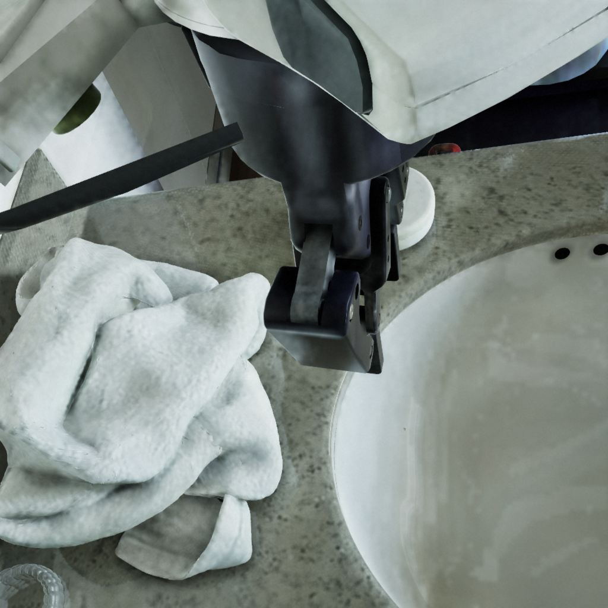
Q: From the camera, how far is the white towel at [142, 437]?
(a) 274 millimeters
(b) 191 millimeters
(c) 393 millimeters
(d) 133 millimeters
A: (c) 393 millimeters
Q: depth from camera for the point at [358, 2]
(a) 114 millimeters
(b) 44 millimeters
(c) 185 millimeters
(d) 71 millimeters
A: (a) 114 millimeters
Q: How much distance separates the camera from the point at [255, 328]?
(a) 265 millimeters
(b) 1444 millimeters
(c) 467 millimeters
(d) 821 millimeters
A: (c) 467 millimeters
Q: For this image, determine the depth of the point at [251, 408].
(a) 434 millimeters
(b) 876 millimeters
(c) 617 millimeters
(d) 1243 millimeters
A: (a) 434 millimeters
Q: Can you tell how far the point at [342, 119] is from the camera?
(a) 180 millimeters
(b) 313 millimeters
(c) 103 millimeters
A: (a) 180 millimeters
Q: For this image, determine the depth of the point at [108, 313].
(a) 458 millimeters
(b) 771 millimeters
(c) 2183 millimeters
(d) 1297 millimeters
A: (a) 458 millimeters
Q: I want to know how far the point at [75, 273] is from the camera.
(a) 213 millimeters
(b) 454 millimeters
A: (b) 454 millimeters
Q: What's the depth to the point at [406, 555]?
(a) 899 millimeters
(b) 1574 millimeters
(c) 513 millimeters
A: (c) 513 millimeters
